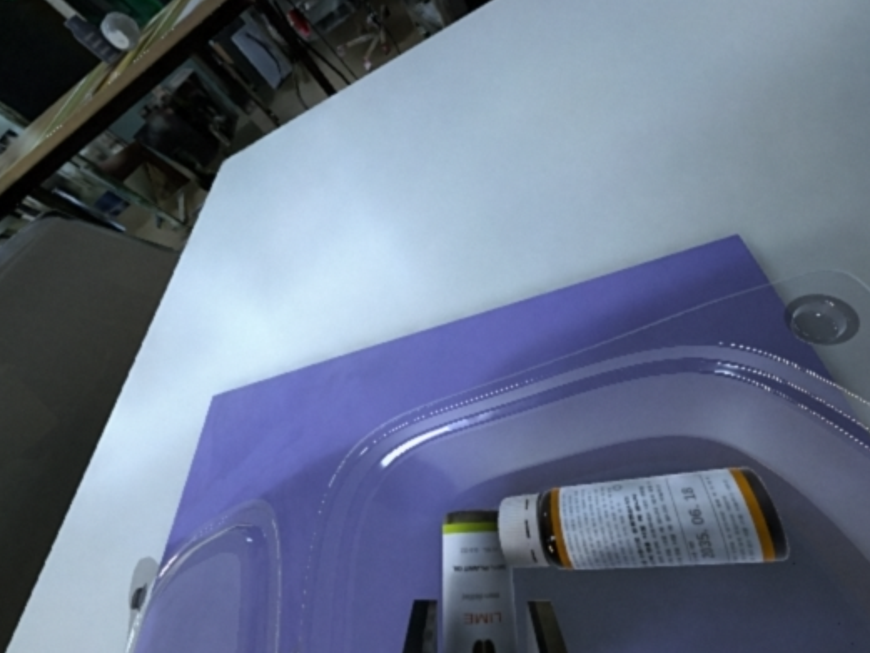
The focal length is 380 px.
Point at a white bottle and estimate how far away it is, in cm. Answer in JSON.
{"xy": [480, 642], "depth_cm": 11.3}
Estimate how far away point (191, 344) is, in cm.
32.2
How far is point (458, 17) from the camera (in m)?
1.507
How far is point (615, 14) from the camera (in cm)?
28.7
